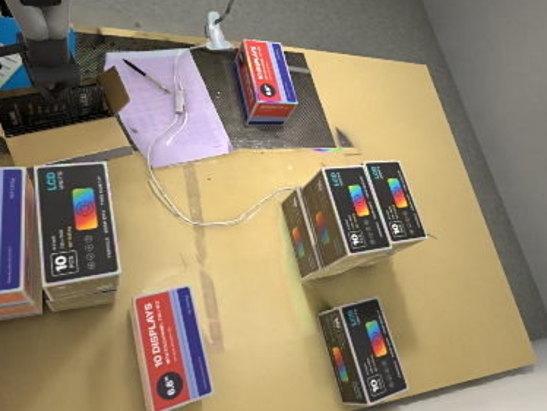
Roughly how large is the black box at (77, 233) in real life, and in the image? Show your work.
Physical size ≈ 19.1 cm
Edges: (73, 164), (82, 295)
Size in pixels = sqrt((82 - 73)^2 + (295 - 164)^2) = 131 px
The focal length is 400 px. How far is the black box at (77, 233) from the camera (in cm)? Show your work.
Depth = focal length * physical size / size in pixels = 400 * 19.1 / 131 = 58.3 cm
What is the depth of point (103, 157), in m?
0.666
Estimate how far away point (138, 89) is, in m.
0.890
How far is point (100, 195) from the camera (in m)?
0.578
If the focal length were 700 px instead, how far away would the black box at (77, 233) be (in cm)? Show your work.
Depth = focal length * physical size / size in pixels = 700 * 19.1 / 131 = 102.1 cm
